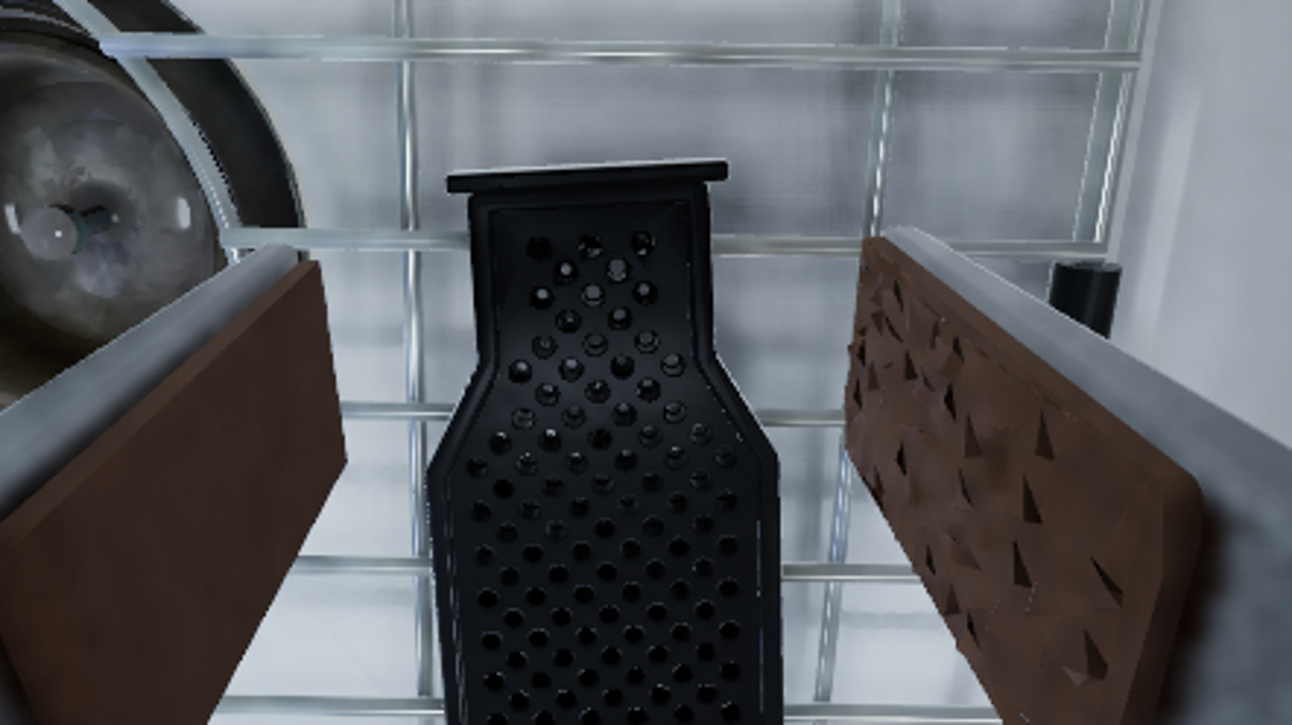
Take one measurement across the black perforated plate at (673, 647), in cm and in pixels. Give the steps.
Actual span ≈ 5.1 cm
Edges: (427, 469), (777, 454)
Span in pixels = sqrt((777 - 427)^2 + (469 - 454)^2) = 350 px
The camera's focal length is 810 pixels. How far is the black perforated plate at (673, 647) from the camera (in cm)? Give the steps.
Distance from the camera = focal length * actual span / span in pixels = 810 * 5.1 / 350 = 11.8 cm
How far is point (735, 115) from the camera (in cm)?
13.8
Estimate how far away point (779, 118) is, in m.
0.137
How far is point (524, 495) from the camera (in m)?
0.120
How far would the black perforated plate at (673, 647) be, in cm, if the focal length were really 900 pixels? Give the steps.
Distance from the camera = focal length * actual span / span in pixels = 900 * 5.1 / 350 = 13.1 cm
